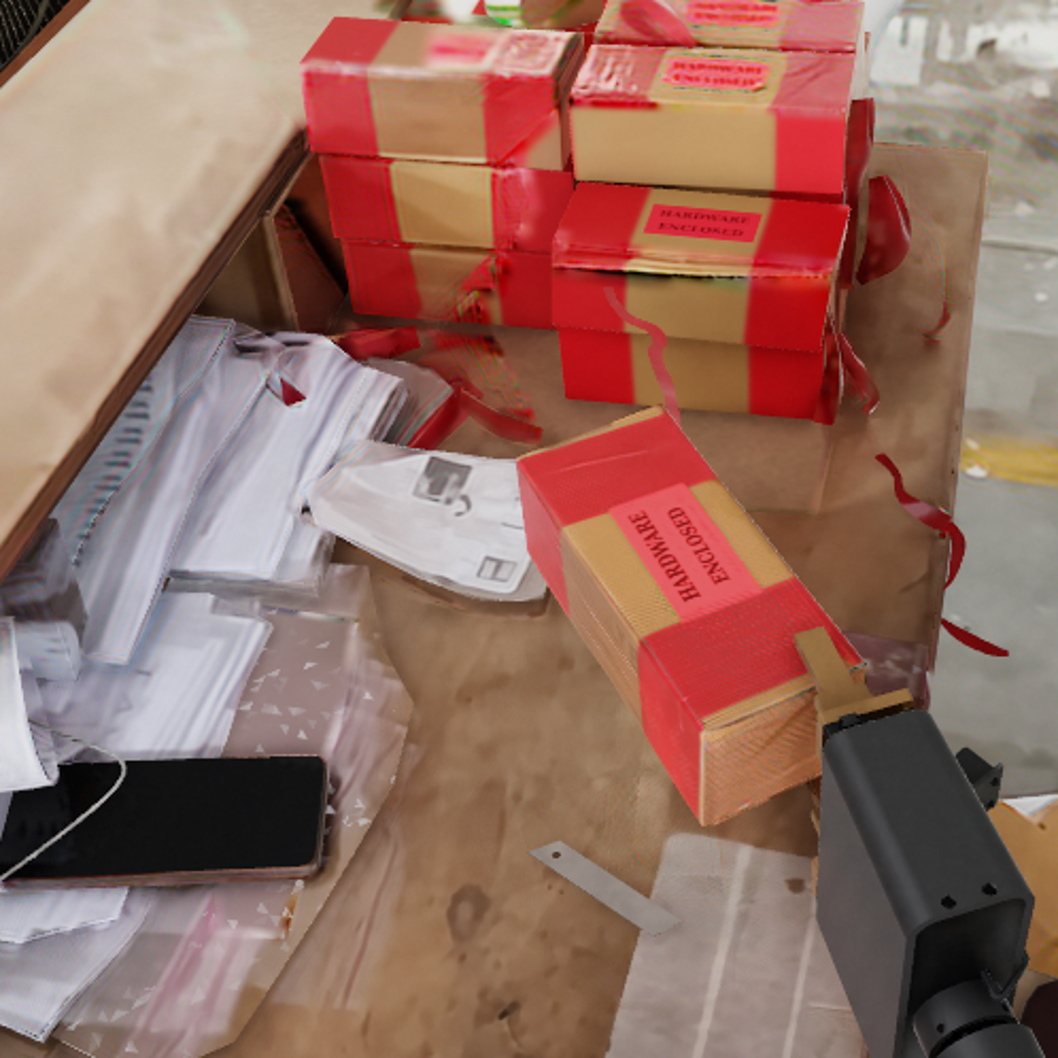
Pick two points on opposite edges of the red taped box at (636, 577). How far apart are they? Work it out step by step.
Physical size ≈ 10.0 cm
Edges: (569, 619), (745, 511)
Size in pixels = √((745 − 569)² + (619 − 511)²) = 206 px
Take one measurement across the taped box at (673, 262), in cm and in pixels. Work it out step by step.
Physical size ≈ 19.2 cm
Edges: (552, 250), (836, 279)
Size in pixels = √((836 − 552)² + (279 − 250)²) = 285 px
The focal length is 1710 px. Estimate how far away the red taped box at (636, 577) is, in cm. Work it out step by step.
Depth = focal length × physical size / size in pixels = 1710 × 10.0 / 206 = 83.0 cm
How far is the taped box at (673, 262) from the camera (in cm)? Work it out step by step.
Depth = focal length × physical size / size in pixels = 1710 × 19.2 / 285 = 115.2 cm
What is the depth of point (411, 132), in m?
1.21
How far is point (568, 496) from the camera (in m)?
0.78
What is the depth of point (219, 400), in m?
1.18
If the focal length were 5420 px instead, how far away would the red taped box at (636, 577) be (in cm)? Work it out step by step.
Depth = focal length × physical size / size in pixels = 5420 × 10.0 / 206 = 263.1 cm
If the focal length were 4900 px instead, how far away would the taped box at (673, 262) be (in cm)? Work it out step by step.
Depth = focal length × physical size / size in pixels = 4900 × 19.2 / 285 = 330.1 cm
